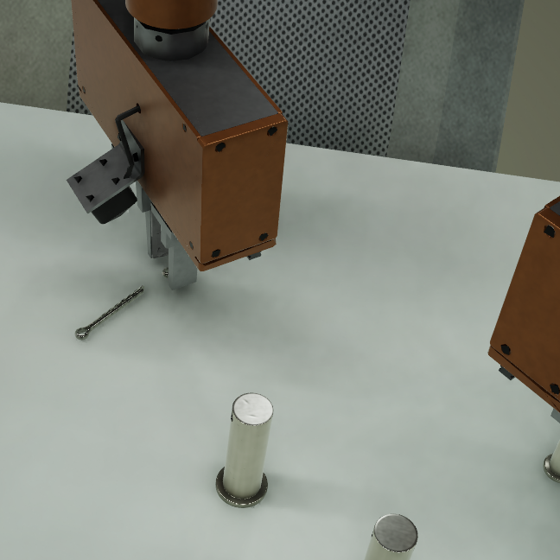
How far is point x=163, y=74 from me, looking through this camera, in centimeters? A rough figure will do. Answer: Approx. 53 centimeters.
Report the point-to-point distance between point x=324, y=73 and point x=163, y=74. Give it in centimeters. A rough figure will do. Answer: Approx. 29 centimeters.
Estimate the camera's range to point x=228, y=421. Give it in centimeters. A rough figure will do. Answer: Approx. 60 centimeters.
